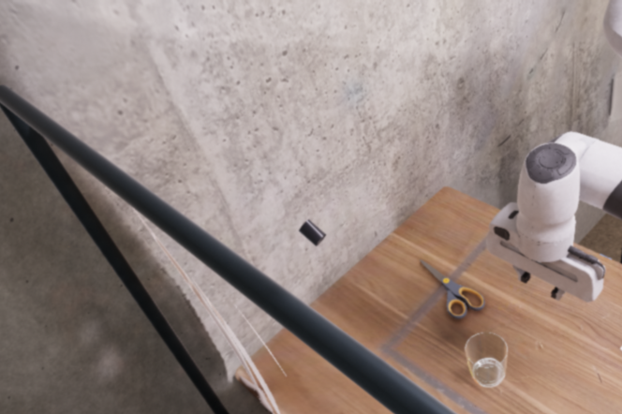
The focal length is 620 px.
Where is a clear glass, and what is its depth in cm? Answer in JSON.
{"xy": [483, 345], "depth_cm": 119.4}
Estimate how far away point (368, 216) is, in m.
1.45
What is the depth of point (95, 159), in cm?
54.4
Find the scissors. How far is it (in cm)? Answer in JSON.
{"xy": [454, 292], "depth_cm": 135.2}
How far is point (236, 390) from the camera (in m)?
1.37
